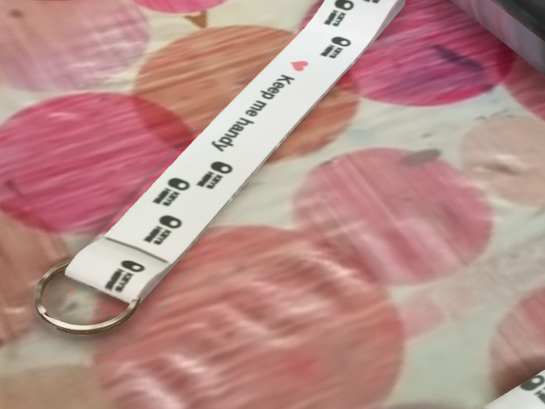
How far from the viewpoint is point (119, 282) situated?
1.079 feet

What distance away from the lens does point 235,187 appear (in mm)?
358

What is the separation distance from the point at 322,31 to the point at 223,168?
0.224 ft

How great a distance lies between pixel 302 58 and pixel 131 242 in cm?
8.8

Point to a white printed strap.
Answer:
(283, 97)

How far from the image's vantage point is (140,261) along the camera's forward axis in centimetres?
33.6

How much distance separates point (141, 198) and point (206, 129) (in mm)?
31

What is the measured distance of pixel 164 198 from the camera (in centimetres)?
35.5

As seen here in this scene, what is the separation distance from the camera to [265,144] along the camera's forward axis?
370 millimetres

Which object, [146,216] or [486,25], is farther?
[486,25]

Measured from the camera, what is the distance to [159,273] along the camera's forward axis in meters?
0.333

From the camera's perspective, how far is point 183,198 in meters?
0.355

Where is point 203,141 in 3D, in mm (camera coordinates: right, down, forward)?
(-18, -17, 371)

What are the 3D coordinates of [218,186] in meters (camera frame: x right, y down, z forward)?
(-0.014, -0.005, 0.358)

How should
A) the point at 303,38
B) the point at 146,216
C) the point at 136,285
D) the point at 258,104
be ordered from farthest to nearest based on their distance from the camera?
the point at 303,38
the point at 258,104
the point at 146,216
the point at 136,285

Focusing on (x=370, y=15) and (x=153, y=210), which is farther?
(x=370, y=15)

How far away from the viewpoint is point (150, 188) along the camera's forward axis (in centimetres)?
35.7
